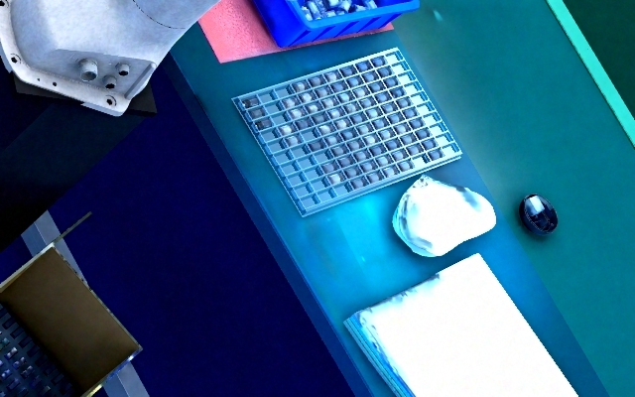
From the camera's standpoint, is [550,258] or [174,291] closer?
[550,258]

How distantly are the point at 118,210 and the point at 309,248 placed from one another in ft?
3.133

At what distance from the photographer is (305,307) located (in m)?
3.067

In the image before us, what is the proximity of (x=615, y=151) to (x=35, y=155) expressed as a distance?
0.932m

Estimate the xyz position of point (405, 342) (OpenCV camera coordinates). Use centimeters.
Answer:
(10.9, 18.0, 307.6)

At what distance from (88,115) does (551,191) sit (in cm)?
74.3

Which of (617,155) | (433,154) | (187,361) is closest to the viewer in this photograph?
(433,154)

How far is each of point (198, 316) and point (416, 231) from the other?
0.884 m

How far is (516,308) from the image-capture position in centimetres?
323.8

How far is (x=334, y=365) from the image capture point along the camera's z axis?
4.114 m

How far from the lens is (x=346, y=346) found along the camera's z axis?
3042mm

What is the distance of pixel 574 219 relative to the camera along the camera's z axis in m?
3.447

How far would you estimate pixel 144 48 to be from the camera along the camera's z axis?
2.939m

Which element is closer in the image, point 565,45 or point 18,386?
point 18,386

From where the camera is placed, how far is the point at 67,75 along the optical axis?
9.698 feet

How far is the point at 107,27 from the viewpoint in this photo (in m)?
2.915

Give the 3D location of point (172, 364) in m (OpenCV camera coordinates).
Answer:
(-0.229, 0.262, 3.895)
